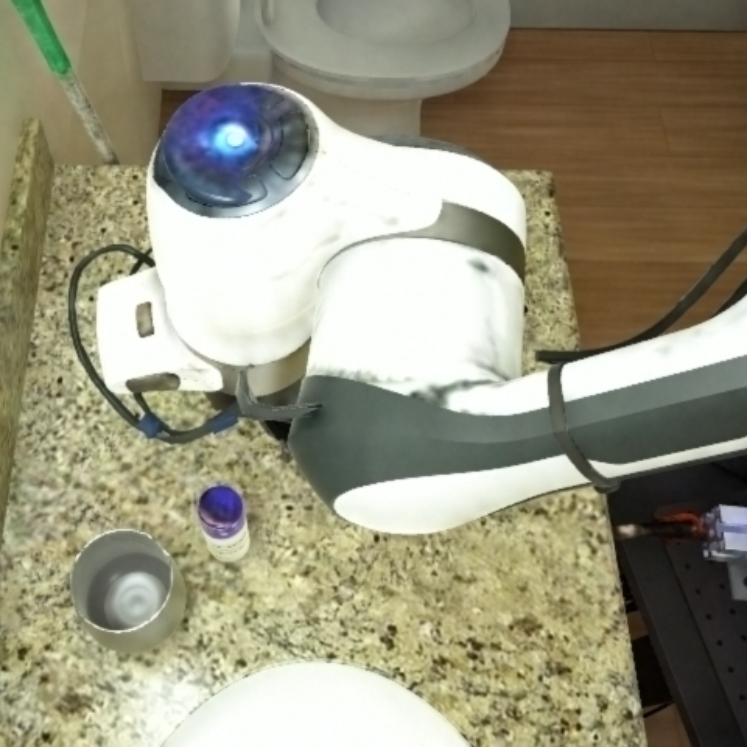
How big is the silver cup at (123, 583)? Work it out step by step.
True span ≈ 10.3 cm
Opposite edges: (99, 534), (155, 647)
Apparent span = √((155 − 99)² + (647 − 534)²) = 126 px
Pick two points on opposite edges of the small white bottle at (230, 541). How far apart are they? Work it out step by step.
True span ≈ 3.6 cm
Opposite edges: (208, 547), (248, 538)
Apparent span = √((248 − 208)² + (547 − 538)²) = 41 px
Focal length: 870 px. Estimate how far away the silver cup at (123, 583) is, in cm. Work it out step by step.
Depth = focal length × true span / apparent span = 870 × 10.3 / 126 = 71.1 cm
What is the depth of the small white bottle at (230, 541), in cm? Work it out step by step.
Depth = focal length × true span / apparent span = 870 × 3.6 / 41 = 76.4 cm
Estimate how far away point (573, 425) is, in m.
0.31
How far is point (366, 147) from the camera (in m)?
0.37
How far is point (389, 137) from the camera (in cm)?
41.3
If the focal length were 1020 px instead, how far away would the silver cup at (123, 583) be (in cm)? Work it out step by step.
Depth = focal length × true span / apparent span = 1020 × 10.3 / 126 = 83.4 cm
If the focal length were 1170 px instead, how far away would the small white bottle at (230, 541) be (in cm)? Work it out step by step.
Depth = focal length × true span / apparent span = 1170 × 3.6 / 41 = 102.7 cm
